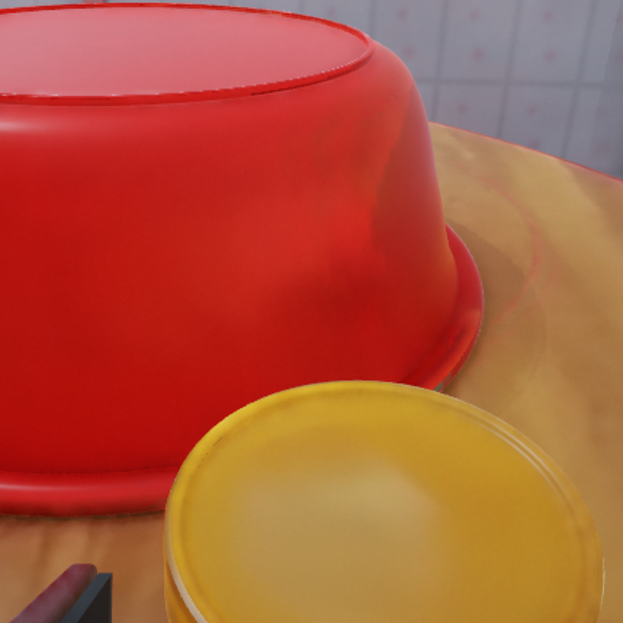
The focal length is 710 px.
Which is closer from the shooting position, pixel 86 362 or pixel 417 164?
pixel 86 362

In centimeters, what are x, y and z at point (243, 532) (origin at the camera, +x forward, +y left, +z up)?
(14.1, 1.3, -4.3)

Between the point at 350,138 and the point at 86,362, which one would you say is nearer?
the point at 86,362

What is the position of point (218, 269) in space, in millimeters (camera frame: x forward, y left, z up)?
(256, 34, 15)

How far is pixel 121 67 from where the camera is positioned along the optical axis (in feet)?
0.99

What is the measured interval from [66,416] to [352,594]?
6.38 inches

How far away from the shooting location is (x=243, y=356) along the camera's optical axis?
0.27 m

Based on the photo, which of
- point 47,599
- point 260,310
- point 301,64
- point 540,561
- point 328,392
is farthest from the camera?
point 301,64

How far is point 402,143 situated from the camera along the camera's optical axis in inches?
12.19

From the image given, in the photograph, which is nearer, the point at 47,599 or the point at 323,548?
the point at 47,599

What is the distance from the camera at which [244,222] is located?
0.839 ft

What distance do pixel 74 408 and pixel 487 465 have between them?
0.524 feet

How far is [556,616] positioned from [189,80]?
0.767 feet

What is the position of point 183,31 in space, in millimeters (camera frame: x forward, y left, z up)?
(387, 72, 157)

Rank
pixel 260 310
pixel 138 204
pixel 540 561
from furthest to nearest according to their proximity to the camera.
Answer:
pixel 260 310 > pixel 138 204 > pixel 540 561

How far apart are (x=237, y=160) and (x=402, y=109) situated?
0.10m

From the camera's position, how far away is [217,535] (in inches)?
5.53

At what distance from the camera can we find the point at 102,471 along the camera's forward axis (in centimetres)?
26.4

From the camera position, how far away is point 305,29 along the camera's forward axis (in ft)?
1.31

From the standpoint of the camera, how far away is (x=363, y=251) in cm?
29.2

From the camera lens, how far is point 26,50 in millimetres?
330

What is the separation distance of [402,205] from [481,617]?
0.685 ft

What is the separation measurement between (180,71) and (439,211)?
146 millimetres
